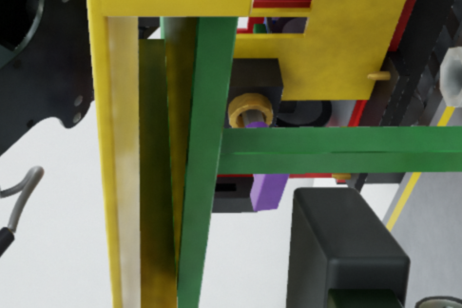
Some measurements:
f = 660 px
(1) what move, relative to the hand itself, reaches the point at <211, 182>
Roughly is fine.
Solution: right 1 centimeter; up 0 centimeters; forward 3 centimeters
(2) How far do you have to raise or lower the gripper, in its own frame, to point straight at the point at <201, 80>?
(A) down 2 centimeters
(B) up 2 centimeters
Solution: (B)
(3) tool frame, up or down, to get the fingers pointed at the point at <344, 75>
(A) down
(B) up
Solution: (A)
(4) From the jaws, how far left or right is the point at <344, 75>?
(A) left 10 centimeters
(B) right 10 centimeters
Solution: (B)
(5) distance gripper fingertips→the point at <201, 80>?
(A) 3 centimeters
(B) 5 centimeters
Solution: (A)
